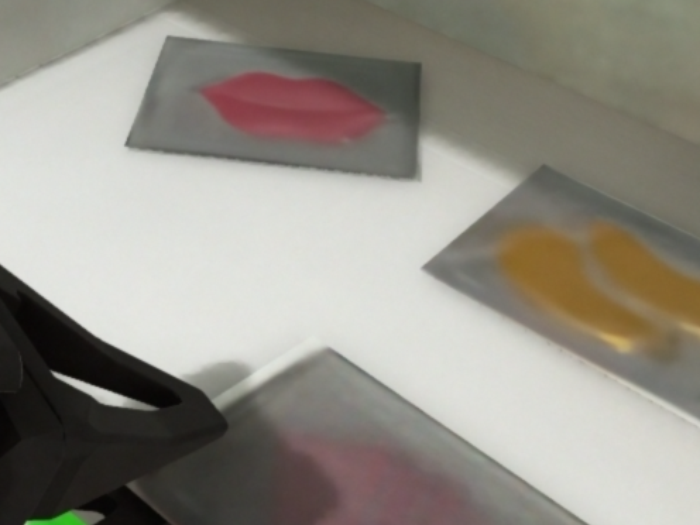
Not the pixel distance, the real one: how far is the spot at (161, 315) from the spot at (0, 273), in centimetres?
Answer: 11.1 cm
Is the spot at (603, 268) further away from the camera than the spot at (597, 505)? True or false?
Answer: True
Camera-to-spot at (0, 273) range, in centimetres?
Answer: 21.3 cm
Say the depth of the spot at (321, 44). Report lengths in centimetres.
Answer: 45.8 cm
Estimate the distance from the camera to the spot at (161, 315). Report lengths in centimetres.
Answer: 32.1 cm
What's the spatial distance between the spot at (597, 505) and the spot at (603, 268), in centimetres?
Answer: 9.7 cm
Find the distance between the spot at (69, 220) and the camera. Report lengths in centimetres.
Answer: 35.2 cm
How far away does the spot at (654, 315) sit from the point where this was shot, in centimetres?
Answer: 33.7 cm
